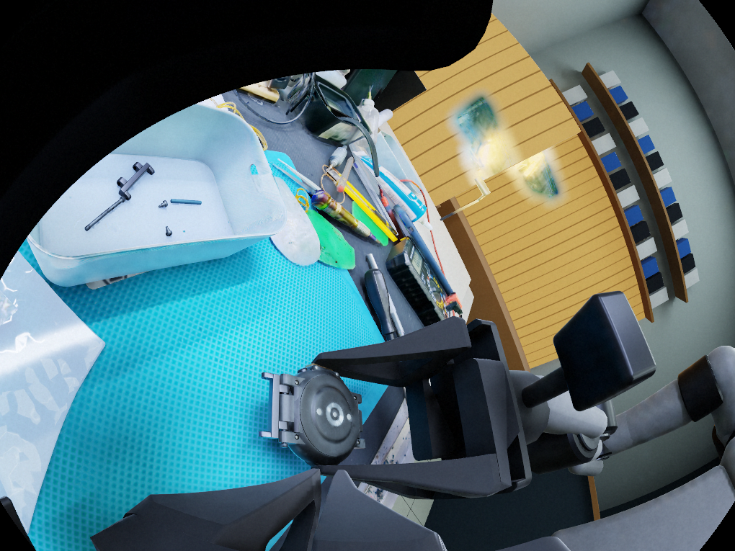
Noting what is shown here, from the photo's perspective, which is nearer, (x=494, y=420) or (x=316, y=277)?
(x=494, y=420)

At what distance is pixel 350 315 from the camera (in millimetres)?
246

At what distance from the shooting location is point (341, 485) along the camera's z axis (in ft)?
0.23

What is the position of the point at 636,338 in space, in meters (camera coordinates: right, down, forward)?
(0.108, 0.025, 0.082)

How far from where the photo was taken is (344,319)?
0.24 m

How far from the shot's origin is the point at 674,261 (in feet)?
3.39

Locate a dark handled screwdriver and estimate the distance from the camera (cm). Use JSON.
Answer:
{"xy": [375, 276], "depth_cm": 27.5}

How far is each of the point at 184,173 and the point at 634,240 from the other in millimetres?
1873

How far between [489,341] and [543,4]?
1.57 m

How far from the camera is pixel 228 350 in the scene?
0.459 feet

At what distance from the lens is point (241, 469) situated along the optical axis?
0.11m

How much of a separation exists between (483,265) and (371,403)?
4.123 feet

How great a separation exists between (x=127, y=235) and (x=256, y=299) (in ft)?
0.28

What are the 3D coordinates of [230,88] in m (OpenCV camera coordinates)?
(-0.008, -0.011, 0.013)

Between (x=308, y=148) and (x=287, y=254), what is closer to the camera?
(x=287, y=254)

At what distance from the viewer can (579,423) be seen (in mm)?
150

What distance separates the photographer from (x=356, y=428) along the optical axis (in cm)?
13.1

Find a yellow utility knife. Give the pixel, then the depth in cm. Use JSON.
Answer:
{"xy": [369, 207], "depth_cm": 36.0}

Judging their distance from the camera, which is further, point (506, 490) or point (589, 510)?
point (589, 510)
